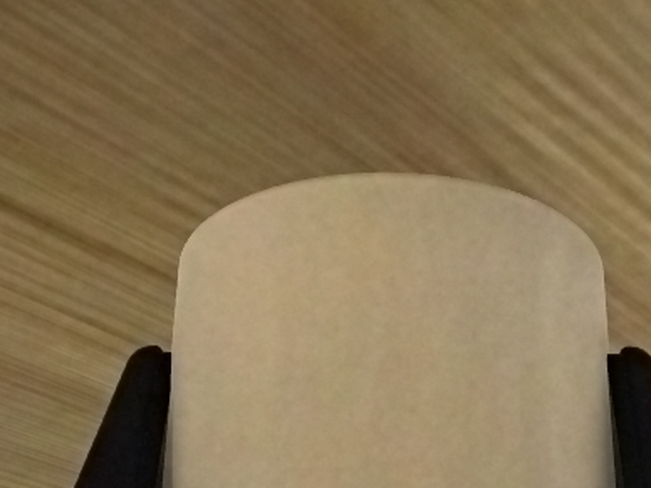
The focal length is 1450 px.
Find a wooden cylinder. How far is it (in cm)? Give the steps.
Pixel: (363, 344)
Edge pixels: (163, 473), (613, 473)
Size in pixels = 613 − 163 = 450 px
Real size ≈ 2.7 cm
Distance = focal length × real size ÷ size in pixels = 1450 × 2.7 ÷ 450 = 8.7 cm
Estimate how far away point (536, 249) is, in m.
0.088
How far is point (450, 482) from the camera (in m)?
0.078
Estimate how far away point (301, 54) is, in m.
0.161
